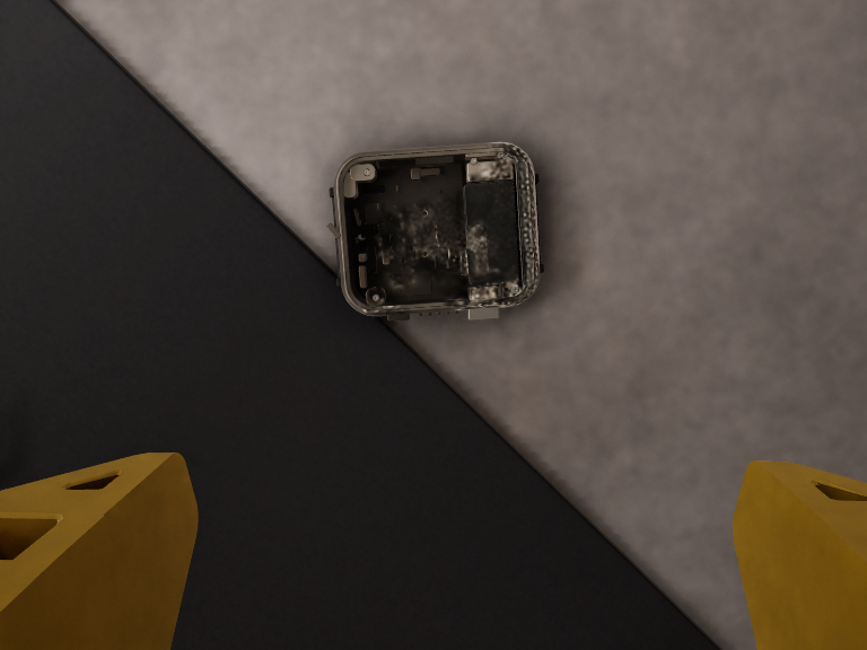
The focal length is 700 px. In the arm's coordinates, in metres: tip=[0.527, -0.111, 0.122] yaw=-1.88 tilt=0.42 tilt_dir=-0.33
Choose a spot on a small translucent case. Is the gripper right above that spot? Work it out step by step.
Small translucent case: pixel (411, 260)
Where the gripper would land: (461, 373)
Offset right in the image ≈ -0.012 m
Offset up in the image ≈ 0.028 m
Image right, in the arm's axes = (cos(yaw), sin(yaw)) = (cos(-1.88), sin(-1.88)) = (-0.304, -0.953)
Image up, in the arm's axes = (-sin(yaw), cos(yaw)) = (0.953, -0.304)
Move = offset right · image right + offset up · image up = -0.012 · (-0.304, -0.953) + 0.028 · (0.953, -0.304) = (0.030, 0.003) m
New position = tip + move = (0.527, -0.111) + (0.030, 0.003) = (0.557, -0.108) m
Length of the move = √(0.030² + 0.003²) = 0.030 m
Lined up (within 0.02 m)? 0.030 ≥ 0.02, so no
